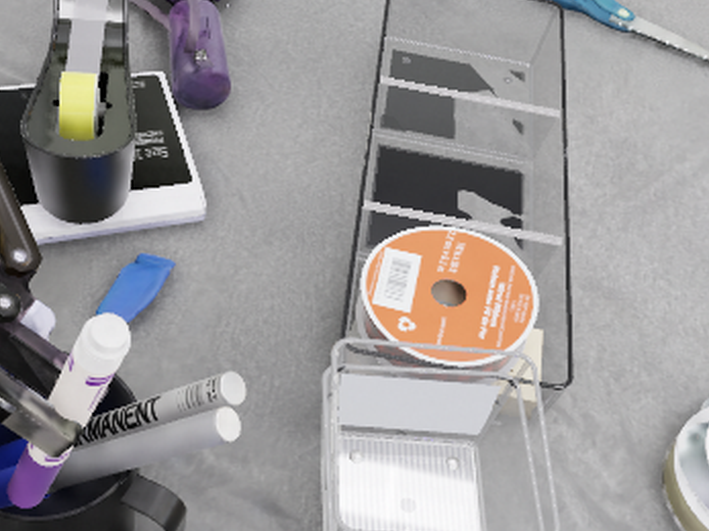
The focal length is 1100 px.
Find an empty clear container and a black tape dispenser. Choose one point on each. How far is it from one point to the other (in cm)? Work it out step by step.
Empty clear container: at (426, 454), depth ≈ 57.6 cm
Black tape dispenser: at (66, 178), depth ≈ 60.6 cm
Offset in the image plane ≈ 24.4 cm
Depth offset = 60.6 − 57.6 = 3.0 cm
Straight-line distance = √(offset in the image plane² + depth offset²) = √(24.4² + 3.0²) = 24.6 cm
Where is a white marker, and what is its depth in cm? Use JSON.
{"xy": [92, 366], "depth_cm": 33.4}
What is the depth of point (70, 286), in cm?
64.0
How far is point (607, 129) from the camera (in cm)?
79.2
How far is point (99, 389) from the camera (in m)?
0.348
